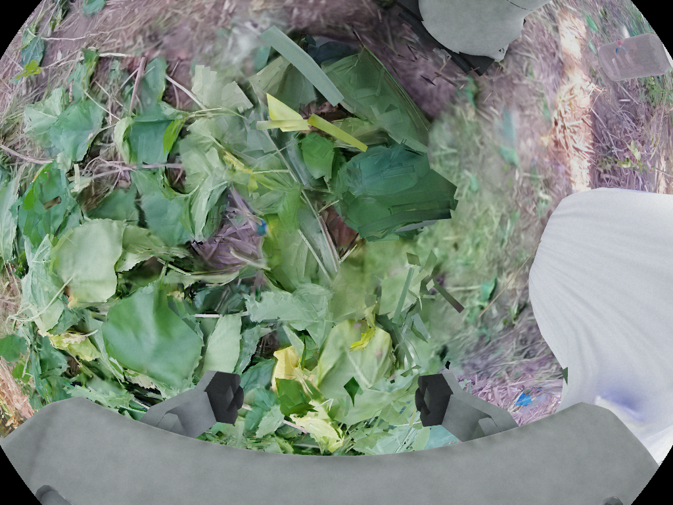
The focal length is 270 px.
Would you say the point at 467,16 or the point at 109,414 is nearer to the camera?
the point at 109,414

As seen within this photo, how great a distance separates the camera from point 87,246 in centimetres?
24.0

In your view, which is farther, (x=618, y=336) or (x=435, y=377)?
(x=618, y=336)

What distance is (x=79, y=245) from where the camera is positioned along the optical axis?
0.234 metres

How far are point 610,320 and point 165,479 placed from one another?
38.4cm

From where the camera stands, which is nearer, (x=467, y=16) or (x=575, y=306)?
(x=467, y=16)

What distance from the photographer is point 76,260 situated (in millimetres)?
238

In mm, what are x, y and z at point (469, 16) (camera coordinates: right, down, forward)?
(168, -297, 213)

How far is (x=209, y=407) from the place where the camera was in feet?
0.285

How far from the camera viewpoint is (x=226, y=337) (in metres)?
0.323

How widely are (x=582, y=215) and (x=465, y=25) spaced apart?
330 mm

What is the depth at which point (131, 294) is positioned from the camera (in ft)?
0.891

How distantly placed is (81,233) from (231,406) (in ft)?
1.073

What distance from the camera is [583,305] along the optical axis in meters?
0.236

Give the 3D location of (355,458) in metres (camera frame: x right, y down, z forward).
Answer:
(0.005, 0.052, 0.054)

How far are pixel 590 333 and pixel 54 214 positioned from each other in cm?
71.9

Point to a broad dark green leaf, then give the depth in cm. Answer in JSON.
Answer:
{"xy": [154, 334], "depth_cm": 28.4}

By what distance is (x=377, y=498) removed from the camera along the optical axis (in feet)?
0.134
